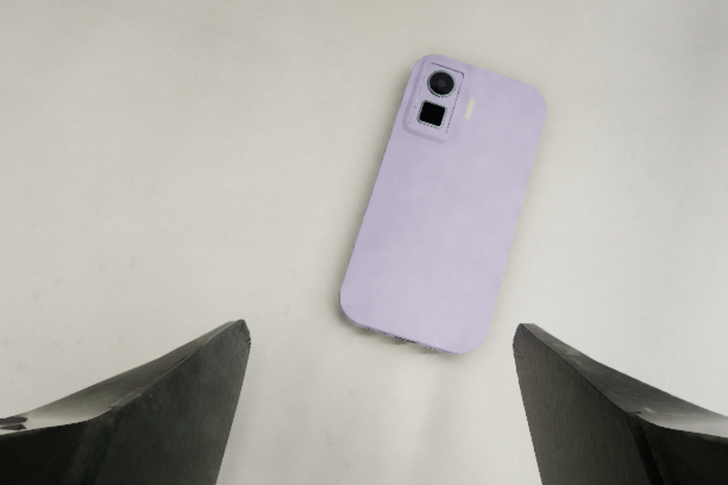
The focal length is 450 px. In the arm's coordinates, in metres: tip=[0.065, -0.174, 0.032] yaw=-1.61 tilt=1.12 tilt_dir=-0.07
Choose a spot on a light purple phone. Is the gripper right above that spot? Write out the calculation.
Light purple phone: at (458, 131)
Where the gripper would land: (369, 336)
Offset right in the image ≈ 0.045 m
Offset up in the image ≈ 0.107 m
Image right, in the arm's axes = (cos(yaw), sin(yaw)) = (cos(-1.61), sin(-1.61)) = (-0.039, -0.999)
Image up, in the arm's axes = (-sin(yaw), cos(yaw)) = (0.999, -0.039)
Move = offset right × image right + offset up × image up = 0.045 × (-0.039, -0.999) + 0.107 × (0.999, -0.039) = (0.105, -0.049) m
Goal = tip + move = (0.065, -0.174) + (0.105, -0.049) = (0.170, -0.223) m
Distance to move = √(0.105² + (-0.049)²) = 0.116 m
Lined up (within 0.02 m)? 0.116 ≥ 0.02, so no
